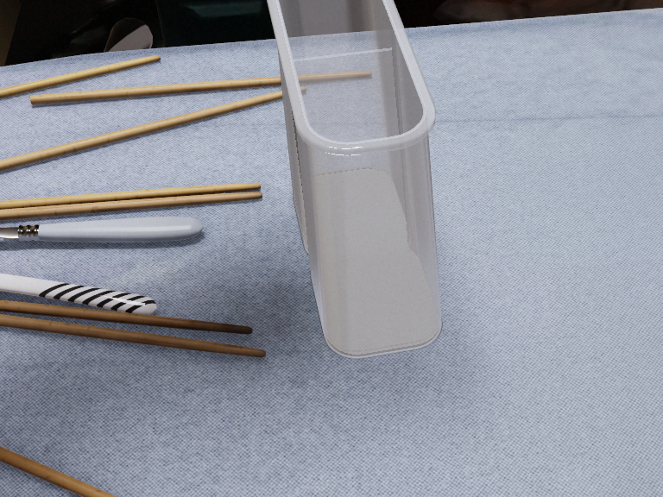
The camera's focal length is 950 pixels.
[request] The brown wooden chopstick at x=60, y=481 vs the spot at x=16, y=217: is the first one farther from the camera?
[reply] no
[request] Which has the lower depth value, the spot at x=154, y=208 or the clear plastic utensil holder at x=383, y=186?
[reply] the clear plastic utensil holder at x=383, y=186
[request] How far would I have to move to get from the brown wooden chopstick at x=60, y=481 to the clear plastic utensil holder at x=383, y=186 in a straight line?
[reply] 21.3 cm
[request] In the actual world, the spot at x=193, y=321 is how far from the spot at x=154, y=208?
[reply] 10.0 cm
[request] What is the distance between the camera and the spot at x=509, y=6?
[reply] 117.7 cm
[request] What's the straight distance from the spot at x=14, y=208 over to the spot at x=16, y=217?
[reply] 0.8 cm
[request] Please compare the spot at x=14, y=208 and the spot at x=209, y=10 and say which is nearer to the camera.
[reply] the spot at x=14, y=208
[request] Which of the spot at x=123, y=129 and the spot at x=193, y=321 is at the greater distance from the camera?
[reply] the spot at x=123, y=129
